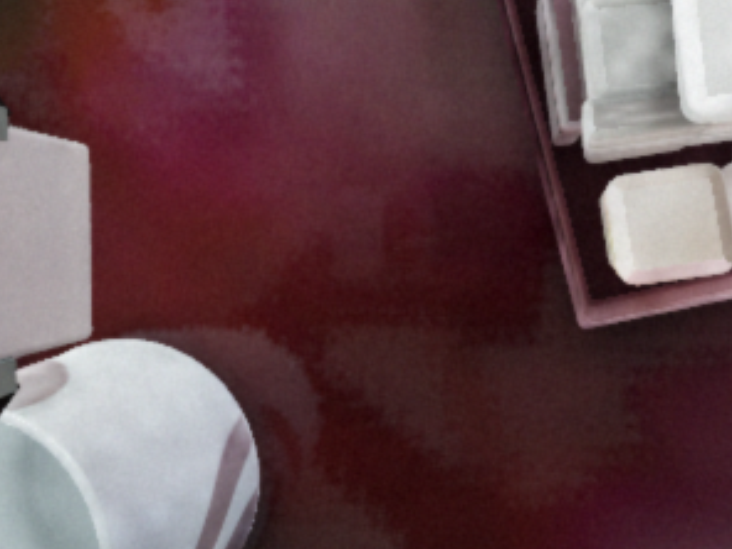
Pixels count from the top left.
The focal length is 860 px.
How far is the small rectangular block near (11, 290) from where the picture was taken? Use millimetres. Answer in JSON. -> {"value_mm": 156}
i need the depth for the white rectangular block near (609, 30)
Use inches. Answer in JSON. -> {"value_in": 7.5}
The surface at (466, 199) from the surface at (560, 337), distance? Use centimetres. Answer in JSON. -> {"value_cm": 5.3}
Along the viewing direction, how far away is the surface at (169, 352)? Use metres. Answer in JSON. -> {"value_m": 0.295}
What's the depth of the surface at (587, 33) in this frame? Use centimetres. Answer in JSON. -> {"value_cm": 19.1}
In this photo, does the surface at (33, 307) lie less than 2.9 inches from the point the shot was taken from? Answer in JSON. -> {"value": false}
